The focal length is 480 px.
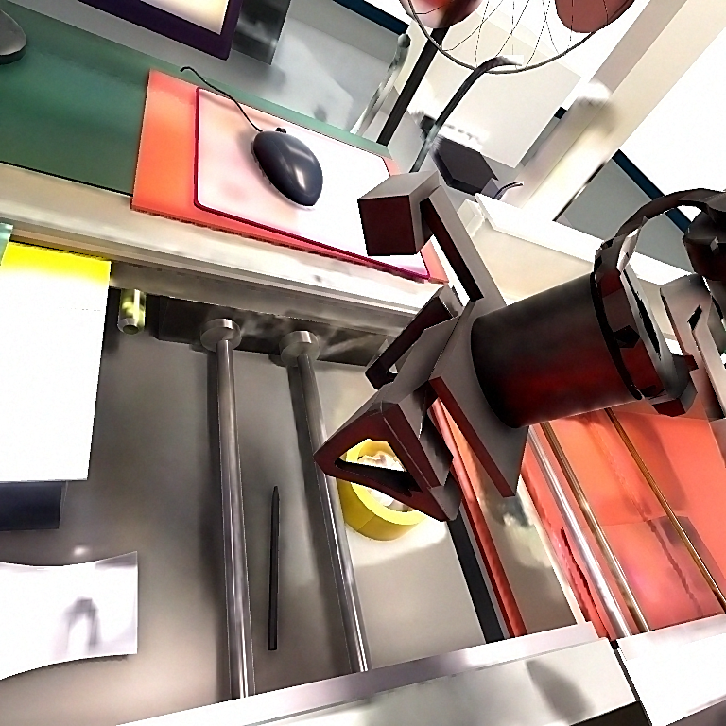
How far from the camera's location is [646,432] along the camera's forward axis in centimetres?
93.6

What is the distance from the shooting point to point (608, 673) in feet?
1.117

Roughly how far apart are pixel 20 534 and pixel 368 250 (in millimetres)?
311

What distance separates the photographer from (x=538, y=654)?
0.326 m

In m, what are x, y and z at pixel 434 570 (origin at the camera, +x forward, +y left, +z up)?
(0.455, -0.067, -0.195)

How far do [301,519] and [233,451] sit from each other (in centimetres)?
8.6

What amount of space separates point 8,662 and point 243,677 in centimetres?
13.3

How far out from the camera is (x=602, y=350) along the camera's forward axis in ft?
0.599

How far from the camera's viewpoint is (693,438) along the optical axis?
1.011 meters

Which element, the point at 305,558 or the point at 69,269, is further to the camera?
the point at 305,558

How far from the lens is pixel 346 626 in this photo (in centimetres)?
36.3

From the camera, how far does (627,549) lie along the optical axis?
68.9 centimetres

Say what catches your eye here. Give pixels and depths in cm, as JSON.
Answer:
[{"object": "thin dark stick", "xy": [273, 584], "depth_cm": 37.5}, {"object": "white flared strip", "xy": [77, 616], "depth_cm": 29.9}, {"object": "computer mouse", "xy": [307, 180], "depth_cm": 50.8}]

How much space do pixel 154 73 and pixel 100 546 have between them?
51.3cm

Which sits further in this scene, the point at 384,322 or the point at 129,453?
the point at 384,322

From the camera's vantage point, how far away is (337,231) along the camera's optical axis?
1.697 ft

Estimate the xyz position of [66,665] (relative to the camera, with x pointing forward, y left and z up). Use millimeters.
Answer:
(297, 182, -186)

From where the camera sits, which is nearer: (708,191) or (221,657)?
(708,191)
